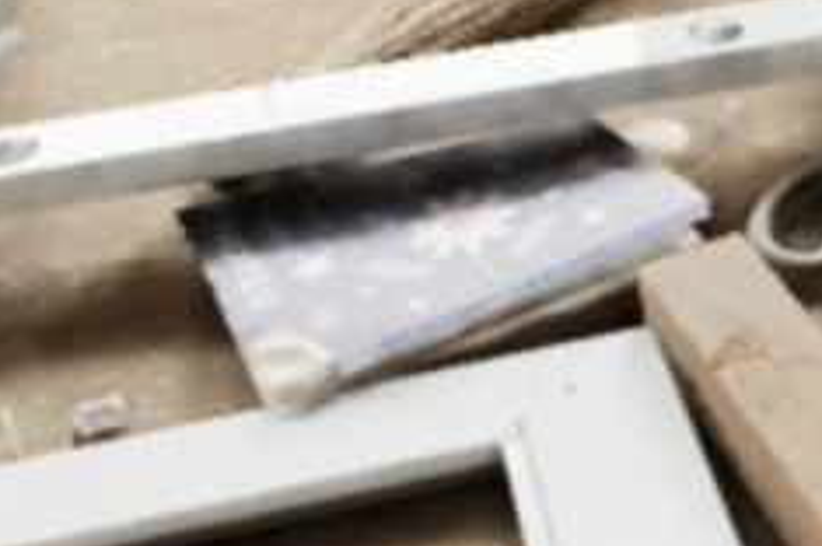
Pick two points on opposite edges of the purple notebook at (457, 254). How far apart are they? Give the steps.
True span ≈ 21.8 cm
Edge pixels: (220, 310), (704, 196)
Span in pixels = √((704 − 220)² + (310 − 196)²) = 497 px
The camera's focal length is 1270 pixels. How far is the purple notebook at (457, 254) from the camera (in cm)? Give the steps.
Depth = focal length × true span / span in pixels = 1270 × 21.8 / 497 = 55.7 cm
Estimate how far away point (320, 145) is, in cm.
59.5
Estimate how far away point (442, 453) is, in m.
0.50
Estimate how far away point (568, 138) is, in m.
0.62
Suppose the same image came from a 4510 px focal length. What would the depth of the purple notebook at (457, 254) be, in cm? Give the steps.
Depth = focal length × true span / span in pixels = 4510 × 21.8 / 497 = 197.8 cm
